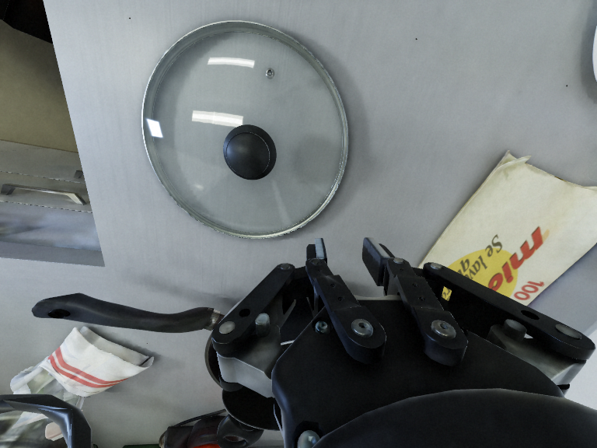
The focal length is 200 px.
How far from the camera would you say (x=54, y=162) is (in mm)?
769

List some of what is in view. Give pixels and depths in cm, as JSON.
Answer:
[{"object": "white towel", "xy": [64, 379], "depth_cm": 34.8}, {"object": "dark frying pan", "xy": [204, 319], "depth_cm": 29.8}, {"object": "glass lid", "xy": [260, 118], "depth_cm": 21.5}]

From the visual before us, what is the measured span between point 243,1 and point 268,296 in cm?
28.2

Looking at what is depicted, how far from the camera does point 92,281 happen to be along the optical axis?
314 millimetres

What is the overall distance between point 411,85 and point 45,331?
2.278 feet

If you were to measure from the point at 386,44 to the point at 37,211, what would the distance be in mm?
758

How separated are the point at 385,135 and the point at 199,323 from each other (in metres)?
0.380

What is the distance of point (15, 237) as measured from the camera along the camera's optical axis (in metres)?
0.367

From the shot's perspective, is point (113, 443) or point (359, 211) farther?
point (113, 443)

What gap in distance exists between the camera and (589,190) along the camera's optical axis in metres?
0.315

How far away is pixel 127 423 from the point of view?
48.8cm

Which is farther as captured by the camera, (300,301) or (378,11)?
(300,301)

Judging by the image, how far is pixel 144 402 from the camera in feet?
1.506

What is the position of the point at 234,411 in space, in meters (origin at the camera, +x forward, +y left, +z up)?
(0.313, 0.102, -0.297)

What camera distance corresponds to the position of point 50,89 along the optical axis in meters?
0.920

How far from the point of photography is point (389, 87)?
0.242 meters

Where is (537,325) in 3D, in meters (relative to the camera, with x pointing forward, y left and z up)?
(0.072, -0.088, -0.037)
